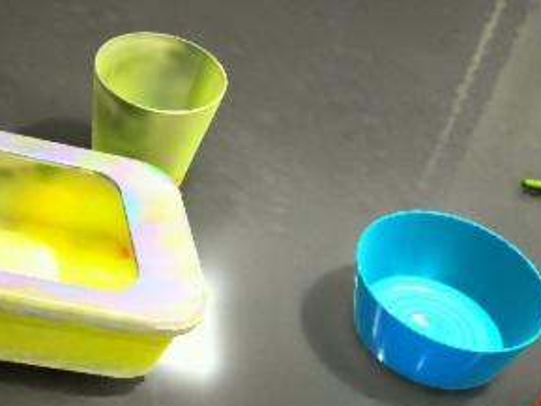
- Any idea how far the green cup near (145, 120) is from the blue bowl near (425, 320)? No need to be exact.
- 21 cm
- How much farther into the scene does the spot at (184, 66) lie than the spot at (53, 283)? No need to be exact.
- 17 cm
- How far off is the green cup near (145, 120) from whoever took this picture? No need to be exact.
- 79 cm
